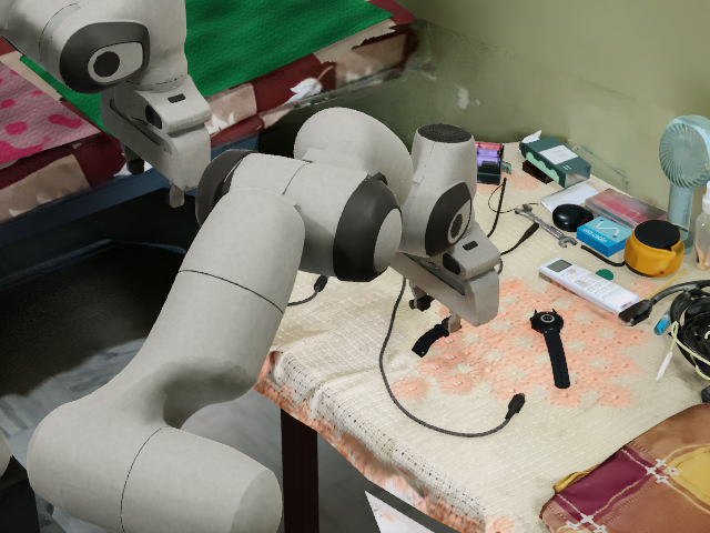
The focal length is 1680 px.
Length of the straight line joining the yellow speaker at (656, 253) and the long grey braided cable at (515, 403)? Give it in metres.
Best guess: 0.37 meters.
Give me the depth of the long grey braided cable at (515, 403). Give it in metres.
The camera is 2.17 meters from the long grey braided cable at (515, 403).
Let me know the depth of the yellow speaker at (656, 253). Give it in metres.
Roughly 2.40 meters from the viewpoint.
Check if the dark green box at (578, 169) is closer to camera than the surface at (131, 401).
No.
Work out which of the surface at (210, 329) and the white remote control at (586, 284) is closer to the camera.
The nearer one is the surface at (210, 329).
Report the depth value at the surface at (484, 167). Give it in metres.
2.61 meters.
